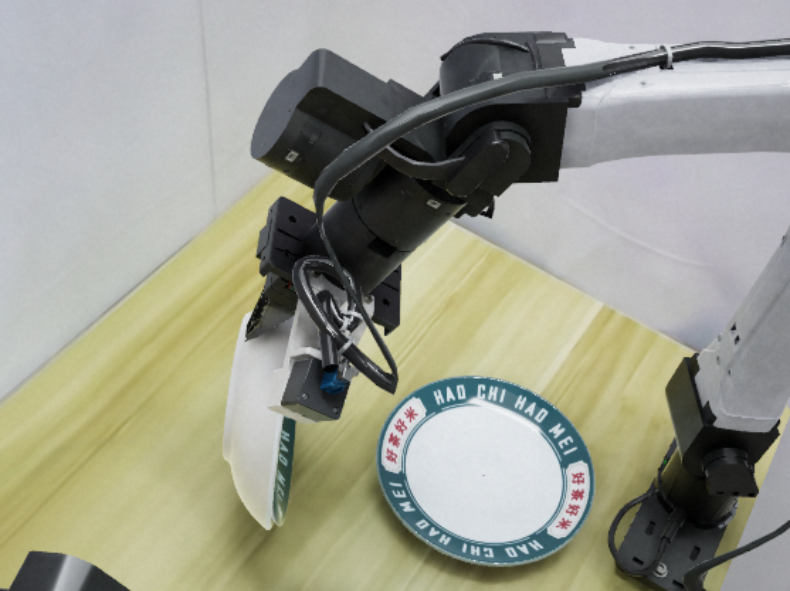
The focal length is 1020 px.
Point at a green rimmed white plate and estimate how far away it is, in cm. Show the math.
Pixel: (518, 472)
Opposite edges: (385, 421), (585, 521)
Apparent span = sqrt((585 - 385)**2 + (521 - 421)**2) = 224 px
True span ~ 18.7 cm
Distance from the camera = focal length * true span / apparent span = 1020 * 18.7 / 224 = 85.2 cm
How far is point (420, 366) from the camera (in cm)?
96.8
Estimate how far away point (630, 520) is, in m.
0.880
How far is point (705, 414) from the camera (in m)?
0.765
